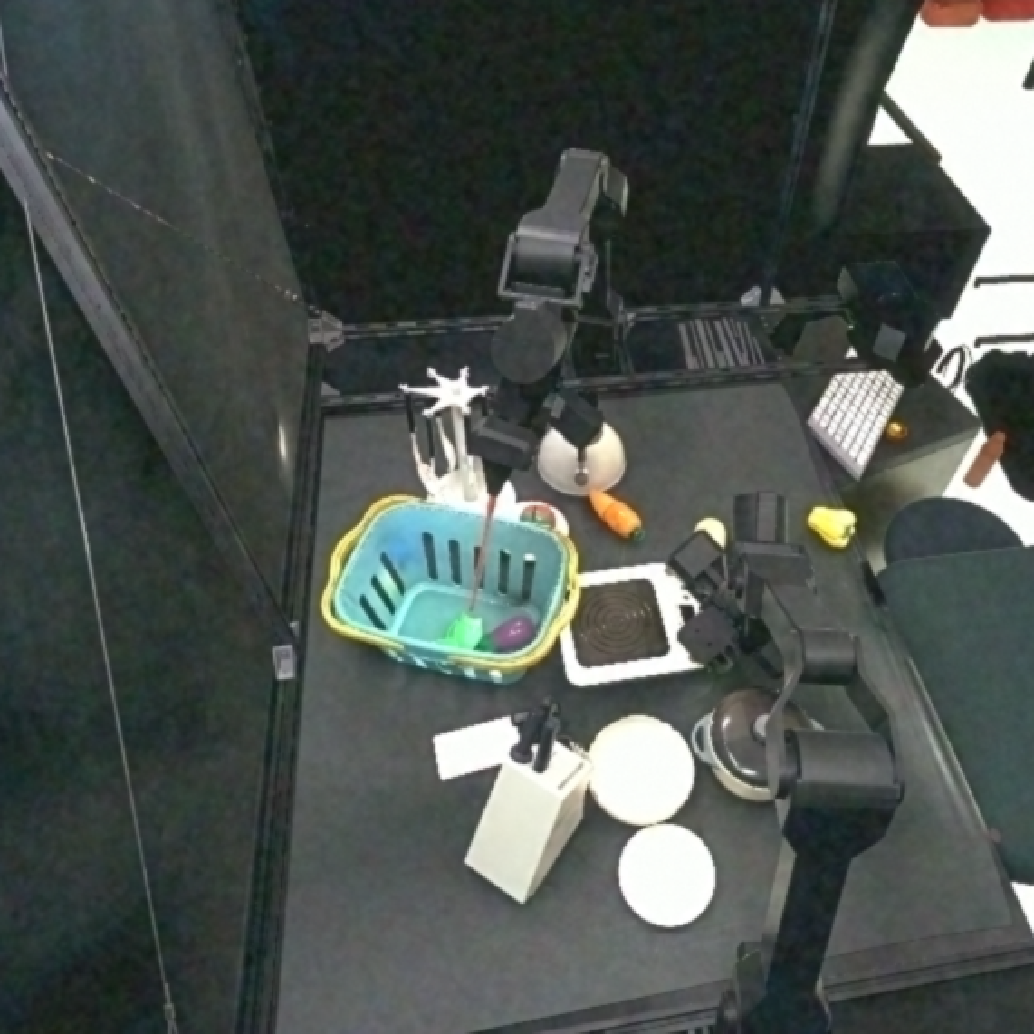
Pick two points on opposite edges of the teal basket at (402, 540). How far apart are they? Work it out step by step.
True span ≈ 27.6 cm
Opposite edges: (331, 564), (573, 615)
Span in the image = √((573 − 331)² + (615 − 564)²) = 247 px
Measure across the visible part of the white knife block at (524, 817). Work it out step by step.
True span ≈ 14.9 cm
Opposite edges: (486, 877), (568, 749)
Span in the image = √((568 − 486)² + (877 − 749)²) = 152 px
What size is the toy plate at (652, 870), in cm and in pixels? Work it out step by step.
True span ≈ 9.8 cm
Opposite edges: (619, 874), (715, 874)
Span in the image = 715 − 619 = 96 px
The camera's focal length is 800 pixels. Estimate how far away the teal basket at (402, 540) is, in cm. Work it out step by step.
Distance from the camera = focal length × true span ÷ span in the image = 800 × 27.6 ÷ 247 = 89.4 cm
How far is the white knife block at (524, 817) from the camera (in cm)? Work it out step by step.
Distance from the camera = focal length × true span ÷ span in the image = 800 × 14.9 ÷ 152 = 78.4 cm
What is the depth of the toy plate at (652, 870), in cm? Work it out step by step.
Distance from the camera = focal length × true span ÷ span in the image = 800 × 9.8 ÷ 96 = 81.7 cm
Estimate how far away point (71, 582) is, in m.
0.504
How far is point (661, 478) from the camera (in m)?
1.165
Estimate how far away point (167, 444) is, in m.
0.653
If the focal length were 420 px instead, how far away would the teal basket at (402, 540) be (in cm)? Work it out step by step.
Distance from the camera = focal length × true span ÷ span in the image = 420 × 27.6 ÷ 247 = 46.9 cm
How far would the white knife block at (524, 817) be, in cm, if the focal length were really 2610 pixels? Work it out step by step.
Distance from the camera = focal length × true span ÷ span in the image = 2610 × 14.9 ÷ 152 = 255.8 cm
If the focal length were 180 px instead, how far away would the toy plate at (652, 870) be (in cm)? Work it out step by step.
Distance from the camera = focal length × true span ÷ span in the image = 180 × 9.8 ÷ 96 = 18.4 cm
